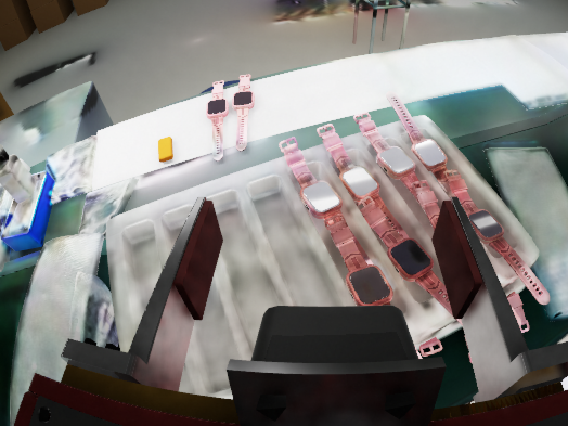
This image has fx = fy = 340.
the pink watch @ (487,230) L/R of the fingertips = right
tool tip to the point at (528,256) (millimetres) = 369
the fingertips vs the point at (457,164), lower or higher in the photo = lower
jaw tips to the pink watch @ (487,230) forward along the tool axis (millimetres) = 186
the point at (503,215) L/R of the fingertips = right
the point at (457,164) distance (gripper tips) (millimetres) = 395
